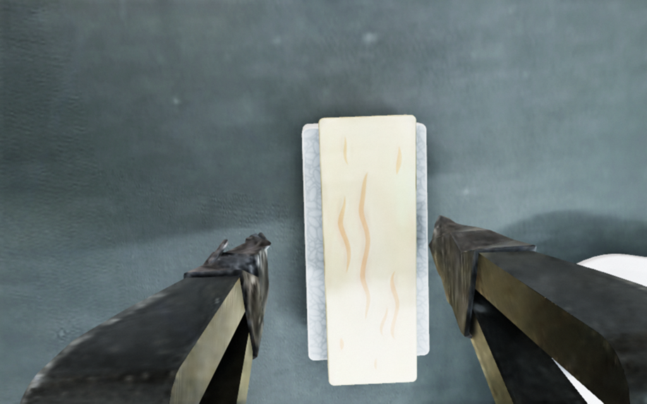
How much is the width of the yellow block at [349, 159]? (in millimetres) 25 millimetres
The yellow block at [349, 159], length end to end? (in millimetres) 75 millimetres
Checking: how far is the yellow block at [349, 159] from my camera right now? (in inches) 5.8 inches
